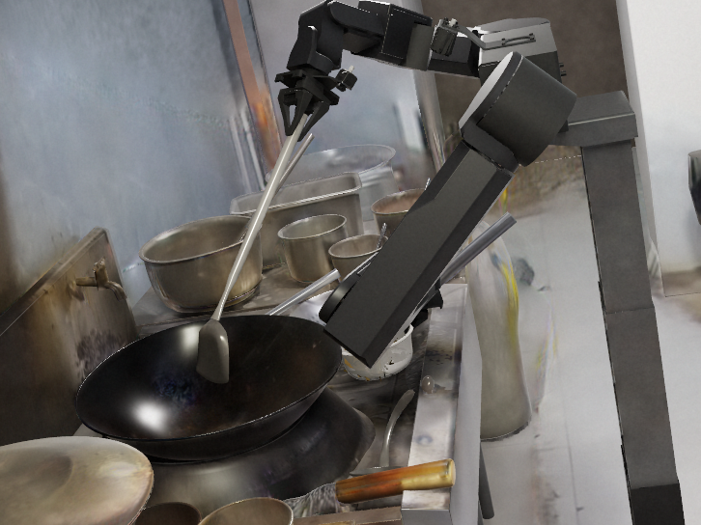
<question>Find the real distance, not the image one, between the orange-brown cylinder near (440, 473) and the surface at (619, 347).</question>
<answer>Somewhere around 37 cm.</answer>
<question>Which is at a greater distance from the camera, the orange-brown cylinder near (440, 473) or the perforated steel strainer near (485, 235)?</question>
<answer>My answer is the perforated steel strainer.</answer>
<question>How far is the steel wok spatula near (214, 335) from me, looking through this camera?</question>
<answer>Looks like 182 cm.</answer>
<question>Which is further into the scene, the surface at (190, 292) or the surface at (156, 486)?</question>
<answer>The surface at (190, 292) sits farther back.</answer>
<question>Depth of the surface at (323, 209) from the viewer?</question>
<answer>Maybe 267 cm.</answer>
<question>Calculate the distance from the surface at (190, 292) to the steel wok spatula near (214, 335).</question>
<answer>Just about 65 cm.</answer>
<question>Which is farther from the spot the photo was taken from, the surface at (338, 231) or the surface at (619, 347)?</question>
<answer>My answer is the surface at (338, 231).</answer>
